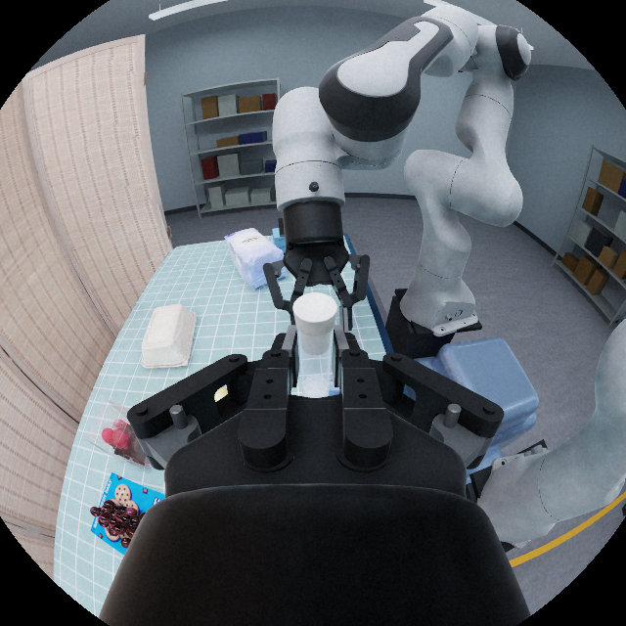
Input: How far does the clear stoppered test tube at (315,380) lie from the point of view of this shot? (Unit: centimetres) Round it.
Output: 15 centimetres
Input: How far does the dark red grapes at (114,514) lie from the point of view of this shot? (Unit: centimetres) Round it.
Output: 20 centimetres
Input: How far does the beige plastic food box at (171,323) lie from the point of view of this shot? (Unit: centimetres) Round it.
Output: 53 centimetres
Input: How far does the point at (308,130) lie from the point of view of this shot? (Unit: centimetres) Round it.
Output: 25 centimetres
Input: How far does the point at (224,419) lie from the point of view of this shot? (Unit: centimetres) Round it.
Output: 10 centimetres
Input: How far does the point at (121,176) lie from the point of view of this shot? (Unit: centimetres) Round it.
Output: 70 centimetres
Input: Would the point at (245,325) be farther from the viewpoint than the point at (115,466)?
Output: yes
